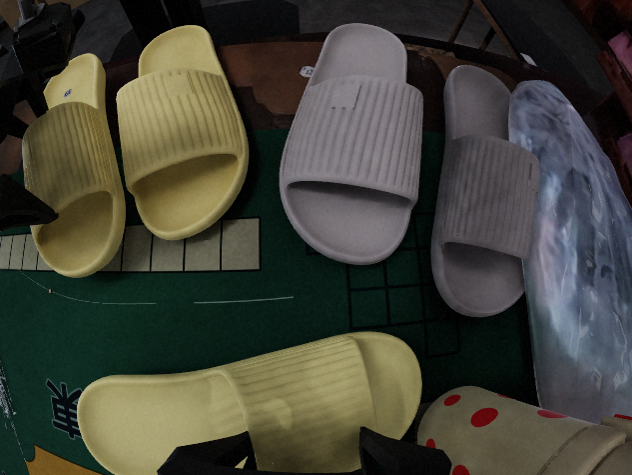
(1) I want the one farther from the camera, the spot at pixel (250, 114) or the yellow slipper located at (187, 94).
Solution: I think the spot at pixel (250, 114).
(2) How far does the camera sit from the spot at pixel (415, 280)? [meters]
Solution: It's about 0.216 m away.
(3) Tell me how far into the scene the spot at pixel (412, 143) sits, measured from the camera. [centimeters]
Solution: About 18.4 cm from the camera.
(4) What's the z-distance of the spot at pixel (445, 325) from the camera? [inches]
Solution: Roughly 8.2 in.
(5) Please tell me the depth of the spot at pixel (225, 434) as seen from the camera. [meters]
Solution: I'd say 0.161 m.
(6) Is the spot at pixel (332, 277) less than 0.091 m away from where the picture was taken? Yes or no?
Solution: no
